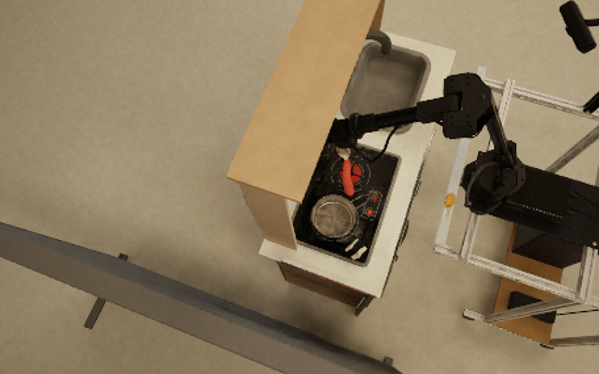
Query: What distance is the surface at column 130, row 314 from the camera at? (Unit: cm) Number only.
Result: 170
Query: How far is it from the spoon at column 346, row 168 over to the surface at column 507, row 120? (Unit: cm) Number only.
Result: 109
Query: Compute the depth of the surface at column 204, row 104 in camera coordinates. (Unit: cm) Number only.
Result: 198
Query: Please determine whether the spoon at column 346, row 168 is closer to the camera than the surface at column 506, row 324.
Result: Yes
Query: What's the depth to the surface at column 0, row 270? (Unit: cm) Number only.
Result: 178
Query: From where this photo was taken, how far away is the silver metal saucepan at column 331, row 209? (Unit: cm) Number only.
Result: 109
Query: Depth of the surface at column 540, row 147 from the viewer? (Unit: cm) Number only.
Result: 185
